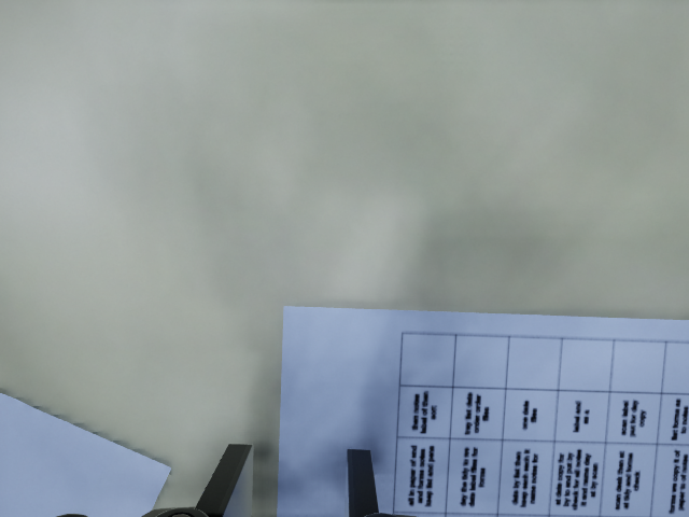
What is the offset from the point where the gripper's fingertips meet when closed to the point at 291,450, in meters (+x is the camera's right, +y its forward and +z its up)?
(-0.003, 0.010, 0.005)

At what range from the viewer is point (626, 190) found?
0.529ft

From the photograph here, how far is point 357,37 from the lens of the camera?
0.155 meters

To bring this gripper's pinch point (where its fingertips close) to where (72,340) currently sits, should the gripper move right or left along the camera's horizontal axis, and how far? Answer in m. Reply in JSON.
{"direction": "left", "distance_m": 0.067}

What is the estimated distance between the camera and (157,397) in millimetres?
162

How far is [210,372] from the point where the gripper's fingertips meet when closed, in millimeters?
40

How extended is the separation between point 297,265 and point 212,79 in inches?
2.31

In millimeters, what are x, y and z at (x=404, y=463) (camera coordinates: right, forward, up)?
(18, 164, -62)

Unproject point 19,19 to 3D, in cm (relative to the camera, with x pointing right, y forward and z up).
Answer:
(-9.1, 15.2, 6.7)

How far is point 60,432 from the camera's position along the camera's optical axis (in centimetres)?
16.0

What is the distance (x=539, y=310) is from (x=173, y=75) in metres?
0.127

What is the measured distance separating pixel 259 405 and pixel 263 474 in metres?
0.021

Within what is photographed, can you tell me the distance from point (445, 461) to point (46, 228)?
0.136 metres

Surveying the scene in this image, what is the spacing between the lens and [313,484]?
163 millimetres

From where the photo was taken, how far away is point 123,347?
0.160 metres

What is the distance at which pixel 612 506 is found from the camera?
16.7 cm

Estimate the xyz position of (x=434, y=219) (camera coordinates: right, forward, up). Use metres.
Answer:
(0.027, 0.160, 0.012)

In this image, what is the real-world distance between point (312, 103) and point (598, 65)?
84mm

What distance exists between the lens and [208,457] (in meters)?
0.164

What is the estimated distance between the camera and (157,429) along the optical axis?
16.3cm

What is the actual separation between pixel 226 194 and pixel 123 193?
0.097 ft
